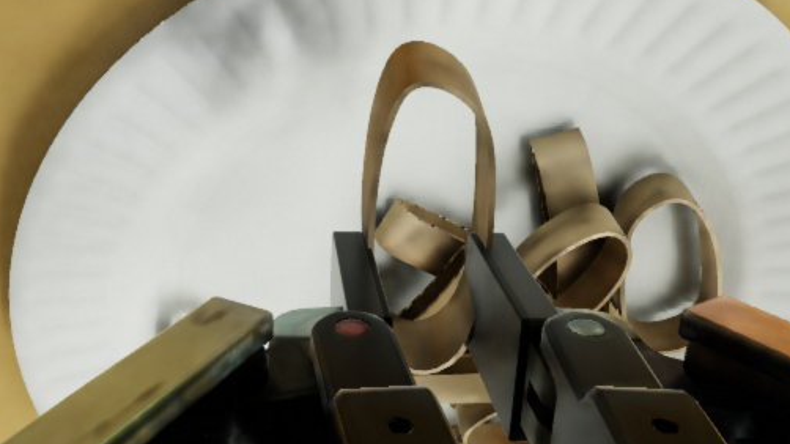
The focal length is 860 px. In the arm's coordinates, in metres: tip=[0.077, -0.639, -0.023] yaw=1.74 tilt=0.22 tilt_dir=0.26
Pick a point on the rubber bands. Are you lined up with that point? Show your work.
Rubber bands: at (644, 191)
Where the gripper would land: (377, 136)
Error right in the picture ≈ 0.069 m
Error up in the picture ≈ -0.013 m
Picture right, in the arm's axes = (cos(yaw), sin(yaw)) = (cos(1.74), sin(1.74)) = (-0.168, 0.986)
Picture up, in the arm's axes = (-sin(yaw), cos(yaw)) = (-0.986, -0.168)
Move = error right × picture right + error up × picture up = 0.069 × (-0.168, 0.986) + (-0.013) × (-0.986, -0.168) = (0.001, 0.070) m
New position = tip + move = (0.077, -0.639) + (0.001, 0.070) = (0.078, -0.569) m
Distance to move = √(0.001² + 0.070²) = 0.070 m
Lined up (within 0.02 m)? 0.070 ≥ 0.02, so no
